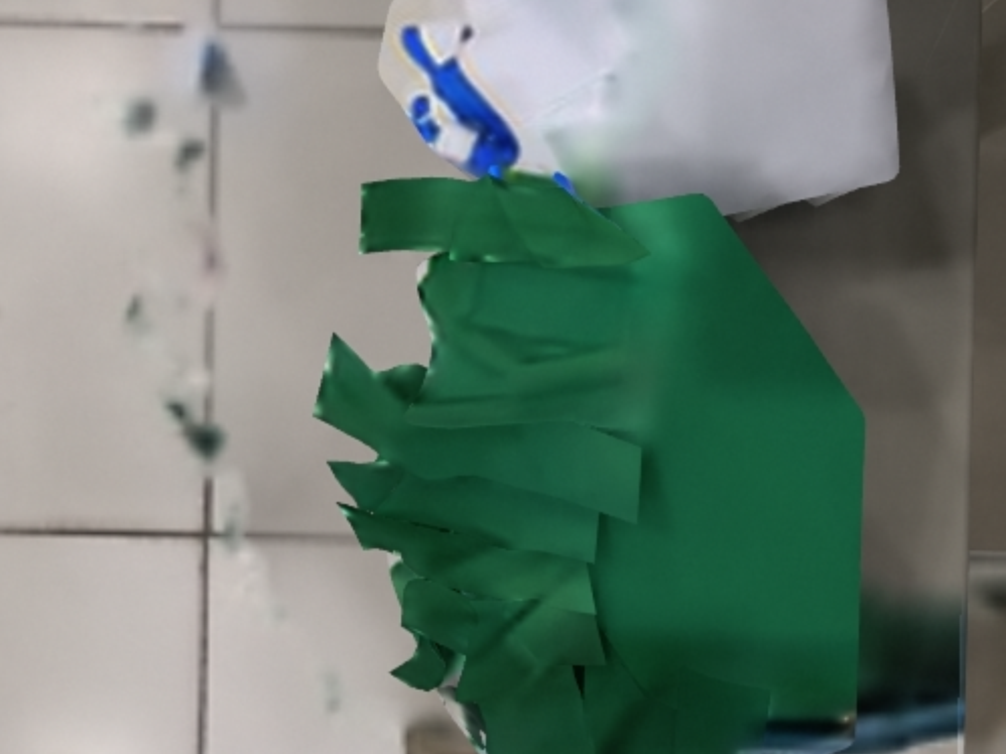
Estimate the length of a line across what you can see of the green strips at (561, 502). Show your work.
True span: about 20.8 cm
Edge pixels: (350, 496), (862, 512)
Span in the image = sqrt((862 - 350)^2 + (512 - 496)^2) = 512 px
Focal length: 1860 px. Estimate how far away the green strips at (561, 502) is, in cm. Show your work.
Distance = focal length * true span / span in the image = 1860 * 20.8 / 512 = 75.6 cm
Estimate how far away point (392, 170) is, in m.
1.122
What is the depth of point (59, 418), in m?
1.128
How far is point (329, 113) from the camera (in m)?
1.119
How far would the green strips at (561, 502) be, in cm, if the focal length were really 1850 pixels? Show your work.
Distance = focal length * true span / span in the image = 1850 * 20.8 / 512 = 75.2 cm
